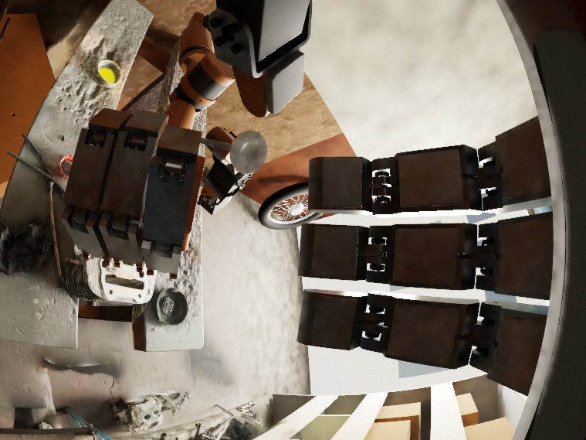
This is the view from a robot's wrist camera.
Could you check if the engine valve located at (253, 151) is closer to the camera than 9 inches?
yes
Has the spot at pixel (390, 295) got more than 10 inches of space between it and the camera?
no
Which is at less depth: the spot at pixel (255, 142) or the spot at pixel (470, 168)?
the spot at pixel (470, 168)
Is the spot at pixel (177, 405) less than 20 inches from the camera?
no
